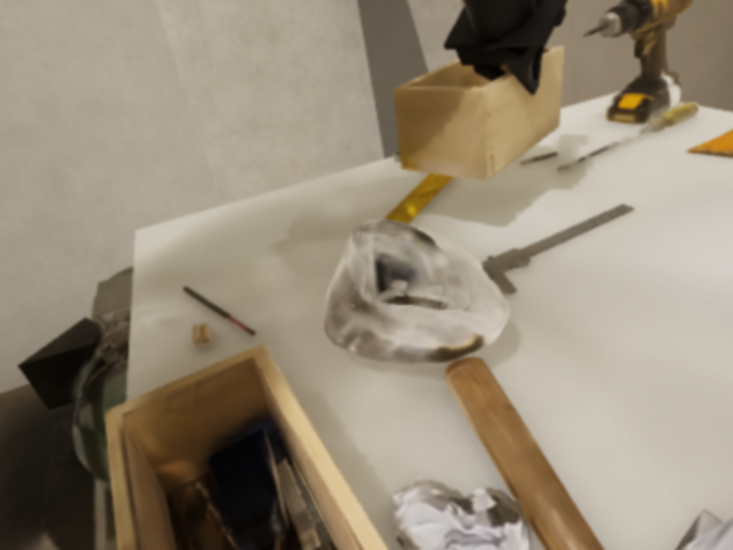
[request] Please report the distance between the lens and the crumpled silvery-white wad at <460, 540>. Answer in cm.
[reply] About 28.1 cm from the camera.
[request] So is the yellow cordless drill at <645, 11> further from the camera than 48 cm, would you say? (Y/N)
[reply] Y
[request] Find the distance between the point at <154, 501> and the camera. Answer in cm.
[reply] 30.3 cm from the camera.
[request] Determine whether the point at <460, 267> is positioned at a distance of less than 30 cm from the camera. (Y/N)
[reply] N
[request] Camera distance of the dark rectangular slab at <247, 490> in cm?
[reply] 31.8 cm or so.
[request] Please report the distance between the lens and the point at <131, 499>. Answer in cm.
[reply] Estimated at 25.5 cm.
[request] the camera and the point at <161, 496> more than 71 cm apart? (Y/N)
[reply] N
